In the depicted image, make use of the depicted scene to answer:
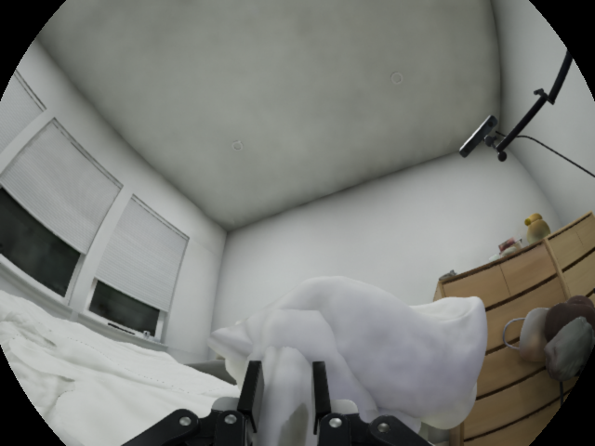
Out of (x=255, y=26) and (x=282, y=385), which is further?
(x=255, y=26)

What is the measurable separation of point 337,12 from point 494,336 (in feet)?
7.461

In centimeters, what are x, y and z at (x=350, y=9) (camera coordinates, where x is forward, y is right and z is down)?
(104.9, 38.4, -155.8)

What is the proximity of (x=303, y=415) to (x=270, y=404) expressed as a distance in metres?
0.021

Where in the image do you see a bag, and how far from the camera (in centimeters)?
(529,318), 57.4 centimeters

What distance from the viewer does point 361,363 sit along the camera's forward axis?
0.133m

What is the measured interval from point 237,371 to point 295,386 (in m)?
0.069

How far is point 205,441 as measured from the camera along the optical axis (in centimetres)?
5.2

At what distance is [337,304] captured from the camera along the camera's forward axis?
170 mm

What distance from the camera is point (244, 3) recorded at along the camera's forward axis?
1003 mm

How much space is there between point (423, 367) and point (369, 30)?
1945mm

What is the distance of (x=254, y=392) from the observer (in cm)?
8.0

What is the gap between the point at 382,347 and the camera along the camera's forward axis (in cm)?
14.0

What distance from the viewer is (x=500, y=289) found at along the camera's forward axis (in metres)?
0.816

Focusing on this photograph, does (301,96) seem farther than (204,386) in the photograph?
Yes

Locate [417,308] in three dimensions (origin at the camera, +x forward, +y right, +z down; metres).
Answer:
(0.260, 0.167, 0.119)

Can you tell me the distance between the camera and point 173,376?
26.74 inches

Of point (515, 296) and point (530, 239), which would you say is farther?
point (530, 239)
